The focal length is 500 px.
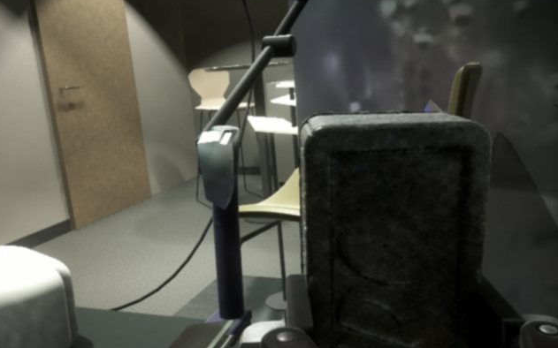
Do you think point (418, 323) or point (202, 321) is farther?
point (202, 321)

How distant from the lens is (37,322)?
1.541 feet

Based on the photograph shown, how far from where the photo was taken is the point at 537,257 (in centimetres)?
131.0

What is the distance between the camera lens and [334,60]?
4.579ft

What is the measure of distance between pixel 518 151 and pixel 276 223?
645 mm

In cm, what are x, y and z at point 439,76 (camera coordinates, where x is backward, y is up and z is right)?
(-130.4, 25.4, 41.6)

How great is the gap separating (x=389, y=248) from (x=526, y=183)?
1291mm

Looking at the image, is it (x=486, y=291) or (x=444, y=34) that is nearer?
(x=486, y=291)

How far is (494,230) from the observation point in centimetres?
133.5

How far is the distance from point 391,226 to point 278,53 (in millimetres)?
548

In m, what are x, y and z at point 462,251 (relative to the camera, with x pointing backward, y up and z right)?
(-0.139, -0.022, 0.051)

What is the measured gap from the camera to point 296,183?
4.349ft

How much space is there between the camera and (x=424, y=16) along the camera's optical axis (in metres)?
1.286

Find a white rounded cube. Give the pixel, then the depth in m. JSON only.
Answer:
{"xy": [25, 287], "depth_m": 0.464}

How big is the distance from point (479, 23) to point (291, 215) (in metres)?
0.699

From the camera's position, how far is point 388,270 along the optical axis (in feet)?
0.465

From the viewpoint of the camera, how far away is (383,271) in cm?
14.2
